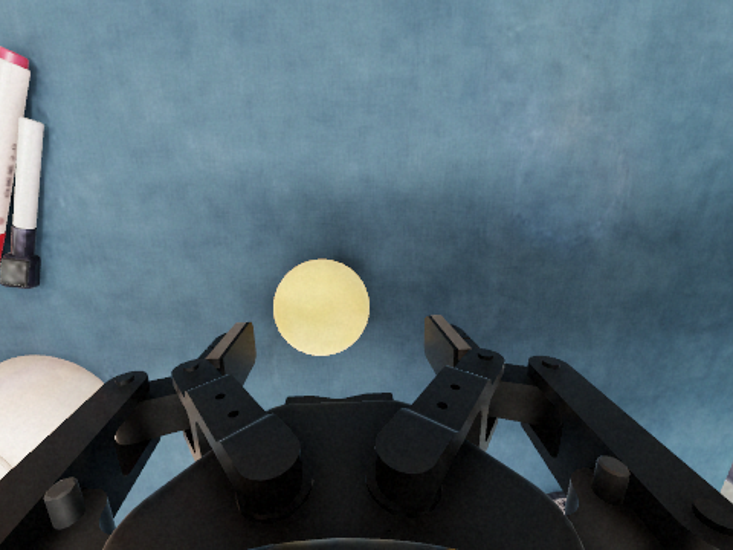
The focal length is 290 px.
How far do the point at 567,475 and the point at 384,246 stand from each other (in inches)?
6.41

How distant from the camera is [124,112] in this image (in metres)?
0.177

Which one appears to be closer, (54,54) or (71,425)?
(71,425)

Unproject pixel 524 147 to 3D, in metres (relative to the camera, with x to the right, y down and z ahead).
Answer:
(0.108, -0.089, 0.215)

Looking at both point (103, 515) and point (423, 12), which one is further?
point (423, 12)

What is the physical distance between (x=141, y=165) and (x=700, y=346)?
1.529 ft

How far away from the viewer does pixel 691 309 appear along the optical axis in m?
0.265

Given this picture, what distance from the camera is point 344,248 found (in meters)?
0.217

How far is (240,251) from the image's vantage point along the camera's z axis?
209 mm

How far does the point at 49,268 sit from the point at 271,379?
0.183 m

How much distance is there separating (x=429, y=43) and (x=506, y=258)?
0.515 ft

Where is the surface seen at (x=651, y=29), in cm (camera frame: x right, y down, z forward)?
(18.2, -15.8, 20.6)

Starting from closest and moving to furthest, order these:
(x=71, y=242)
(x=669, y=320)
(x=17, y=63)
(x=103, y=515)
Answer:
(x=103, y=515)
(x=17, y=63)
(x=71, y=242)
(x=669, y=320)

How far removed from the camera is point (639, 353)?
10.68 inches

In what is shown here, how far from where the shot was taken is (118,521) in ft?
0.842

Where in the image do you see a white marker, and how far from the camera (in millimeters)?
[3, 145], 163 millimeters

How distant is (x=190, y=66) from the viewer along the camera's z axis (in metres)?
0.176

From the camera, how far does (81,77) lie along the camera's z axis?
6.68 inches
